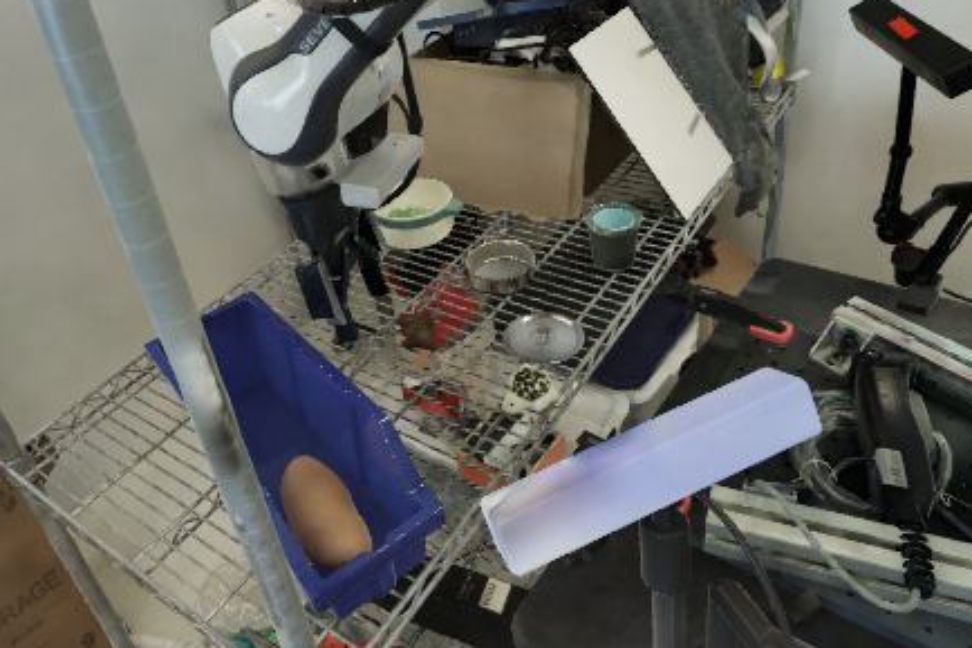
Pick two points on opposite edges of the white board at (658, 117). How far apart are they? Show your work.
True span ≈ 29.8 cm
Endpoints: (598, 29), (709, 192)
Apparent span = √((709 − 598)² + (192 − 29)²) = 197 px
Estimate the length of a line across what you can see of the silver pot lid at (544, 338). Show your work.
True span ≈ 9.8 cm
Endpoints: (503, 338), (583, 338)
Apparent span = 583 − 503 = 80 px
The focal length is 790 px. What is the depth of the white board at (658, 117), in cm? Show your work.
Distance from the camera = focal length × true span / apparent span = 790 × 29.8 / 197 = 119.5 cm
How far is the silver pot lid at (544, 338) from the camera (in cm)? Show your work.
Distance from the camera = focal length × true span / apparent span = 790 × 9.8 / 80 = 96.8 cm
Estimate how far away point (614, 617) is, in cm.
62.2
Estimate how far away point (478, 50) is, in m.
1.362
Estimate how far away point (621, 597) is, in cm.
63.6
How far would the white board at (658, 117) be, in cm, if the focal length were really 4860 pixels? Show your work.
Distance from the camera = focal length × true span / apparent span = 4860 × 29.8 / 197 = 735.2 cm
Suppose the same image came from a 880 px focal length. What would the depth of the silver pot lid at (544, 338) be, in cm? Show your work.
Distance from the camera = focal length × true span / apparent span = 880 × 9.8 / 80 = 107.8 cm
